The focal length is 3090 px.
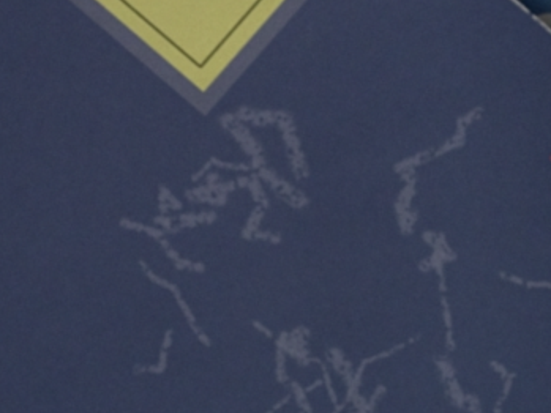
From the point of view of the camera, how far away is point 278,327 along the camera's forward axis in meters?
0.381

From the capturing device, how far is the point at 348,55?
388mm

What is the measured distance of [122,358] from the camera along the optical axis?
378 mm

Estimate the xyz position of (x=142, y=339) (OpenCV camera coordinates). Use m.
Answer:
(-0.016, 0.016, 0.379)

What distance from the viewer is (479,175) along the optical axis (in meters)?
0.387

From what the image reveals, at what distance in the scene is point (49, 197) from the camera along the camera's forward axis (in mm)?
380

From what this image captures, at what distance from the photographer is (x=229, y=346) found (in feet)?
1.247

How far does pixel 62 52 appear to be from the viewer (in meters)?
0.383

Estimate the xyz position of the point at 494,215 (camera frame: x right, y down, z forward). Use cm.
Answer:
(2.7, 0.1, 38.7)

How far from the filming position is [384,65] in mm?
388

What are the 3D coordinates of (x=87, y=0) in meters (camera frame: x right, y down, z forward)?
(-0.023, -0.026, 0.385)

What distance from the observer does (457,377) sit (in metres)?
0.383
